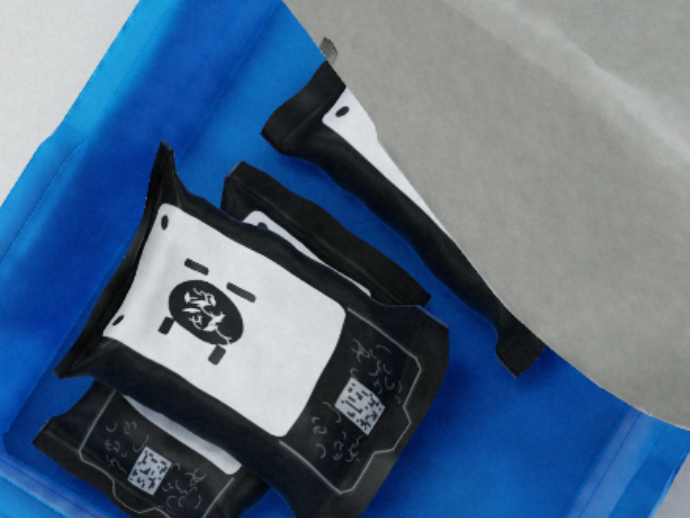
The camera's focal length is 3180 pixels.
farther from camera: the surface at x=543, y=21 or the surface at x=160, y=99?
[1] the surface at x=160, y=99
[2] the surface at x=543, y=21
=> 1
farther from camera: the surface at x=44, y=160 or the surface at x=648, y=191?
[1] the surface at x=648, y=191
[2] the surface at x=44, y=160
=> 2
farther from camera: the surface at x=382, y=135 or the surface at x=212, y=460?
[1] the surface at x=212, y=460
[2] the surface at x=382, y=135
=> 1
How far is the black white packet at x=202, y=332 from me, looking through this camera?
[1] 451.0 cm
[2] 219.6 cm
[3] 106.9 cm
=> 3
